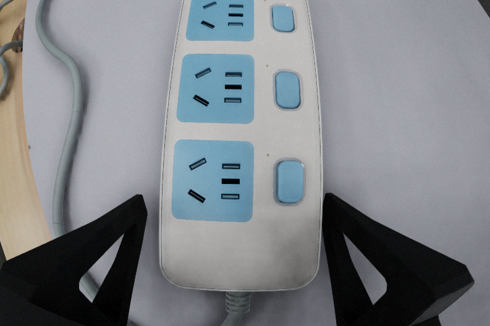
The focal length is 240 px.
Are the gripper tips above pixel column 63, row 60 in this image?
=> No.
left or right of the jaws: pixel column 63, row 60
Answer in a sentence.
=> To grasp pixel column 63, row 60, the jaws have to slide left.
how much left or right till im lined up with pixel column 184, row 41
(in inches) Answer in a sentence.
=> The side-to-side move that centers the gripper on pixel column 184, row 41 is 1.0 inches to the left.
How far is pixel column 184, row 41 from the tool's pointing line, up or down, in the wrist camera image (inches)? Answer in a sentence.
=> In end-effector coordinates, the vertical delta from the gripper's pointing axis to pixel column 184, row 41 is 2.8 inches up.
